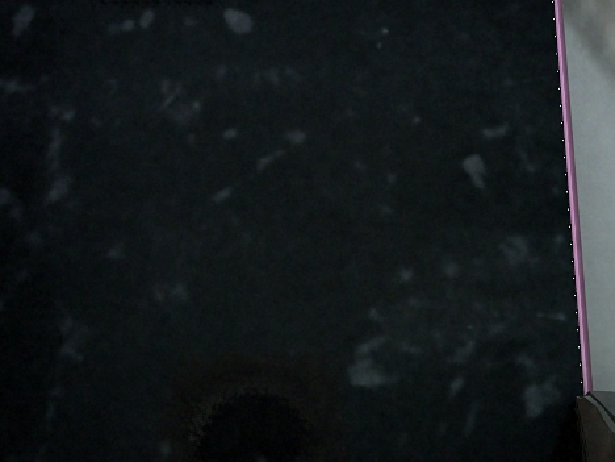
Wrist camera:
Report the depth value at the surface at x=37, y=378.
A: 1.9 inches
B: 0.9 inches
C: 4.0 inches
C

How long would a straight line from the surface at x=37, y=378 to the surface at x=72, y=145 be?
A: 0.9 inches
B: 0.5 inches
C: 0.2 inches
D: 0.1 inches
A

Can you tell how far the surface at x=455, y=219 is from the camera?
A: 4.2 inches
B: 9.0 inches
A

Is the camera more than 7 inches away from the surface at x=196, y=391?
A: No
B: Yes
A

Distance between the surface at x=241, y=225 and the surface at x=196, y=391 please
0.6 inches

What's the distance to the surface at x=136, y=460 from the camera position?
A: 5.8 inches
B: 3.9 inches
B

Is it more than 2 inches from the camera to the surface at x=185, y=406?
A: No
B: Yes
B

